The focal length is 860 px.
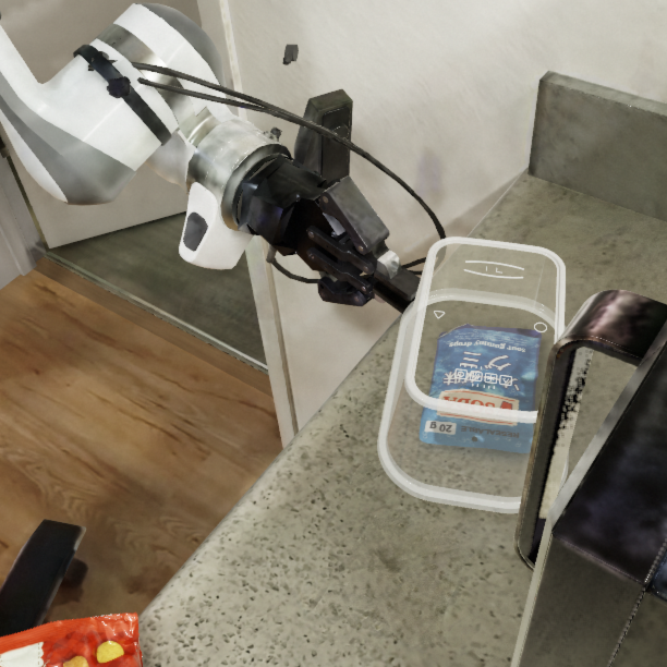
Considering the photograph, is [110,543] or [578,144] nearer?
[578,144]

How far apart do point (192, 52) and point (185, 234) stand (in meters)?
0.154

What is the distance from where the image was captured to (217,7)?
0.920 meters

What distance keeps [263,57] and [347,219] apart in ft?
1.193

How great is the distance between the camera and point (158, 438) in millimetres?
1705

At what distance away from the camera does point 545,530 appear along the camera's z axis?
0.276 meters

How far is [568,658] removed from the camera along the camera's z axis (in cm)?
29.3

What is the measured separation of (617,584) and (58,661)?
36.0cm

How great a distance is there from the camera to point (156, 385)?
1.799m

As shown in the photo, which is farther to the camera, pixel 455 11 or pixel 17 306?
pixel 17 306

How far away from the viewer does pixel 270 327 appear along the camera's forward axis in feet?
4.266

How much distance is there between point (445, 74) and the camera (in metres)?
0.813

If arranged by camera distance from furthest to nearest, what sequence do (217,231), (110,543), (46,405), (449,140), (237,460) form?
(46,405)
(237,460)
(110,543)
(449,140)
(217,231)

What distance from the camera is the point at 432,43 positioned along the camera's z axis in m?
0.799

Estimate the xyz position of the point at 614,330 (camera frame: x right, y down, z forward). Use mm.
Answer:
(109, -1, 333)

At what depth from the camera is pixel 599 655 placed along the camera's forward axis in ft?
0.912

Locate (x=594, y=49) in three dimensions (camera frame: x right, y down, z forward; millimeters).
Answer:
(215, -234, 706)

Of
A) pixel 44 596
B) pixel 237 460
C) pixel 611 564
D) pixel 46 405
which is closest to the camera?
pixel 611 564

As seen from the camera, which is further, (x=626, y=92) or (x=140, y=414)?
(x=140, y=414)

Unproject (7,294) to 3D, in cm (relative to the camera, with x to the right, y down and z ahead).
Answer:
(-76.6, -9.1, 201.6)

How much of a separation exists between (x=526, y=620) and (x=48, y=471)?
1508mm

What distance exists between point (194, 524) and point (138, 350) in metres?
0.466

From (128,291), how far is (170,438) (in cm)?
44.8
